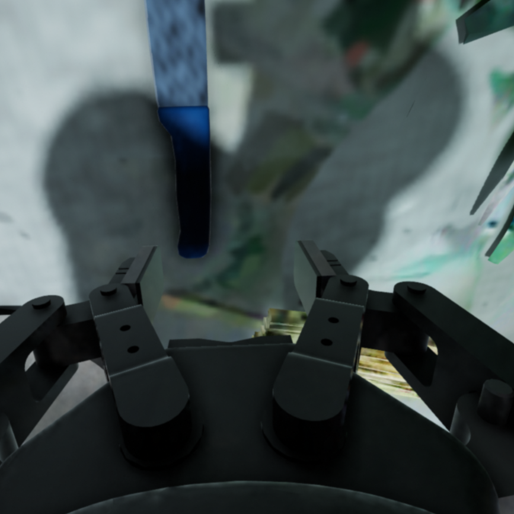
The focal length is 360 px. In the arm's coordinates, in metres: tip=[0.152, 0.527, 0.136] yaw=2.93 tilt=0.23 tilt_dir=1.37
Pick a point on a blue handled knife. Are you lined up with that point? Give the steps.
Blue handled knife: at (176, 12)
Spot straight below the gripper: (224, 183)
Offset right in the picture ≈ -0.019 m
Offset up in the picture ≈ 0.091 m
Picture right, in the arm's axes = (cos(yaw), sin(yaw)) = (cos(2.93), sin(2.93)) = (-0.978, 0.210)
Picture up, in the arm's axes = (-sin(yaw), cos(yaw)) = (-0.210, -0.978)
Move = offset right × picture right + offset up × picture up = -0.019 × (-0.978, 0.210) + 0.091 × (-0.210, -0.978) = (-0.001, -0.093) m
New position = tip + move = (0.152, 0.527) + (-0.001, -0.093) = (0.151, 0.434) m
Length of the move = √((-0.001)² + (-0.093)²) = 0.093 m
Lined up (within 0.02 m)? 0.093 ≥ 0.02, so no
